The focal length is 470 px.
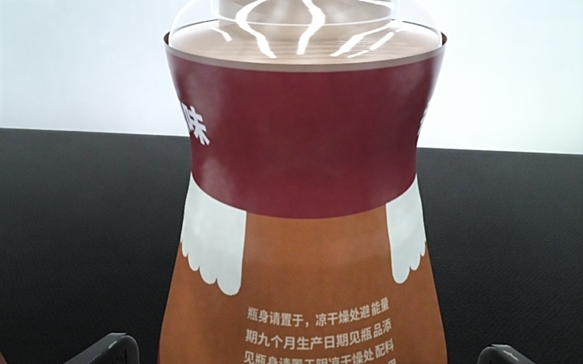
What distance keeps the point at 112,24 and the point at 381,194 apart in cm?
38.1

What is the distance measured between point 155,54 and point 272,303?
1.202ft

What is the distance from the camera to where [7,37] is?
15.75 inches

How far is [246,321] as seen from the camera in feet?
0.214

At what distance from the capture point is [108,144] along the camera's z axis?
39.4 cm

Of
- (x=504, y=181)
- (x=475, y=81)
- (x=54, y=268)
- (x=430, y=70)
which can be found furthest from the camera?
(x=475, y=81)

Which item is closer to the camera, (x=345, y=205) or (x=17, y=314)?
(x=345, y=205)

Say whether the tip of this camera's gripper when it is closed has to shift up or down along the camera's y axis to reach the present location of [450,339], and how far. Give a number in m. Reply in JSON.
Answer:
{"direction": "down", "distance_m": 0.020}

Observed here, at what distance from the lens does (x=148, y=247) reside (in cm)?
26.0

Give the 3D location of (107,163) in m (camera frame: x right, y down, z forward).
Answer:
(-0.140, -0.014, 0.360)

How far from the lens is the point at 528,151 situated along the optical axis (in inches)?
15.25

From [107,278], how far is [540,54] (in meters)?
0.335

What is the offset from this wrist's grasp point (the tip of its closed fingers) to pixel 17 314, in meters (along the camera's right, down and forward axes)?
(-0.127, 0.014, 0.098)

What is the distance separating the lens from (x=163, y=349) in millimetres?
82

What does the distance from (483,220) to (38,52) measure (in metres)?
0.377

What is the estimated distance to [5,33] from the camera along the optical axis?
39.9 cm

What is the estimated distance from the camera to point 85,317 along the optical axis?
0.212 m

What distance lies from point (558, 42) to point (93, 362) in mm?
373

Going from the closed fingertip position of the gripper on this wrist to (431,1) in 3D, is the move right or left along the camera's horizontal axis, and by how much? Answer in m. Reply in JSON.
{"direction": "right", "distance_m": 0.100}

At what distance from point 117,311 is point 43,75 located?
0.284m

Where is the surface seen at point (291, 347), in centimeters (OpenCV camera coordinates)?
(0.0, 2.3, 6.4)

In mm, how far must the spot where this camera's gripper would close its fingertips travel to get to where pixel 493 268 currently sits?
163

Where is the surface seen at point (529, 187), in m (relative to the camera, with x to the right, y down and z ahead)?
(0.163, 0.004, 0.322)

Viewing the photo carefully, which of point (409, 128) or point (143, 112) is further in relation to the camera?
point (143, 112)

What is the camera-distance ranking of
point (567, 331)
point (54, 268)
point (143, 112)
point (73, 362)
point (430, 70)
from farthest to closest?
1. point (143, 112)
2. point (54, 268)
3. point (567, 331)
4. point (73, 362)
5. point (430, 70)

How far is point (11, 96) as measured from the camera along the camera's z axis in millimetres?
425

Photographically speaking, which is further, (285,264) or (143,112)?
(143,112)
